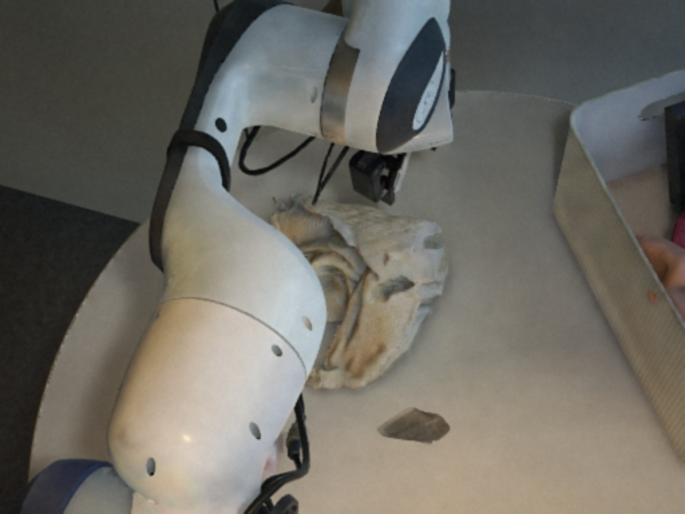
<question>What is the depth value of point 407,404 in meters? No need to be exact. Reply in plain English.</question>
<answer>Somewhere near 1.3 m.</answer>
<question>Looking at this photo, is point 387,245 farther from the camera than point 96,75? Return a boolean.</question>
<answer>False</answer>
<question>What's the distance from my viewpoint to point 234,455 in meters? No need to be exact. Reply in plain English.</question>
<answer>0.7 m or so.</answer>
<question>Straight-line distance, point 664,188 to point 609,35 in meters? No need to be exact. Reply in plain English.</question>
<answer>I get 0.4 m.</answer>
